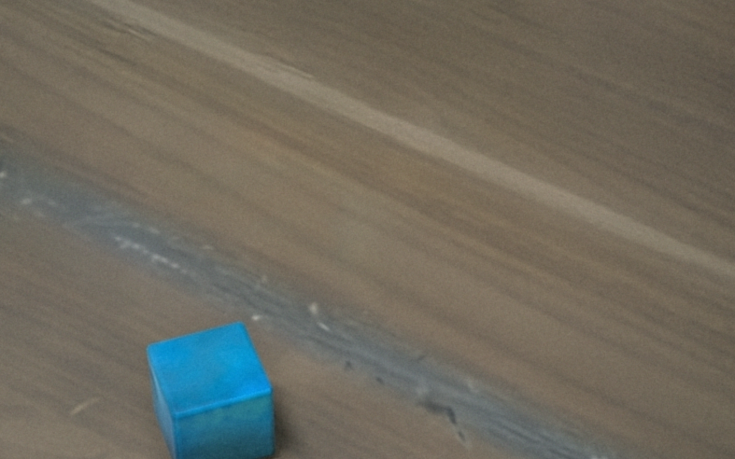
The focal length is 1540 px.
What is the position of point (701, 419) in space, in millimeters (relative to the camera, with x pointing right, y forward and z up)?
(97, 449, -55)

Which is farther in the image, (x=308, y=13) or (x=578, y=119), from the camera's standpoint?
(x=308, y=13)

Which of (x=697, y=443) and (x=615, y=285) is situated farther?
(x=615, y=285)

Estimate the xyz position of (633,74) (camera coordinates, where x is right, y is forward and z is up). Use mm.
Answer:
(99, 575, 58)

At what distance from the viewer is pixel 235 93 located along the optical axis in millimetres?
564

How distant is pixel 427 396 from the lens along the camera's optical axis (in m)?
0.454

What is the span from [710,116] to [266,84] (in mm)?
161

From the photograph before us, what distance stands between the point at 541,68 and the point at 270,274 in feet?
0.486

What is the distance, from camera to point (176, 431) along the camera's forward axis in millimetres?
414

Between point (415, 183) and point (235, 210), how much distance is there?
0.062 meters

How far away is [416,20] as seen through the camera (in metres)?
0.601

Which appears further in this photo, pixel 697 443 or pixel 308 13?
pixel 308 13

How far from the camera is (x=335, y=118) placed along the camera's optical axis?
0.554 metres

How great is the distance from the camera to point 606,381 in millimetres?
460

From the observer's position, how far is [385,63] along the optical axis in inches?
22.79

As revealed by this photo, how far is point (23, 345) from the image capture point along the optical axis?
46.8 cm

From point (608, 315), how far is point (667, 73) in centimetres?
13.3
